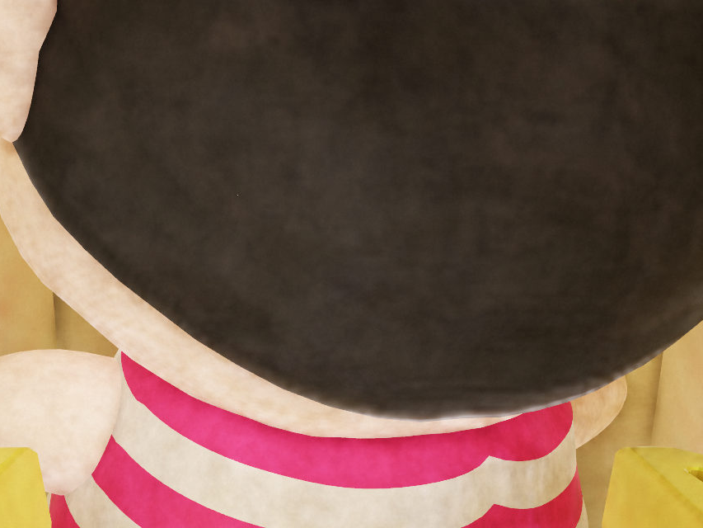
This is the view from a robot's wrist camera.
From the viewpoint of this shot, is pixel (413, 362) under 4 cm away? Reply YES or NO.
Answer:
NO
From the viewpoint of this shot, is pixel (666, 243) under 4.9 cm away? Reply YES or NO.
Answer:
NO
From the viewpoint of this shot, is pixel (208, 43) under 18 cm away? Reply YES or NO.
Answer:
YES
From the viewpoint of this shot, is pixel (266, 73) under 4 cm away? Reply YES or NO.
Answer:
NO
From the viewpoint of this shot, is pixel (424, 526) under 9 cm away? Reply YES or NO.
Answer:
NO
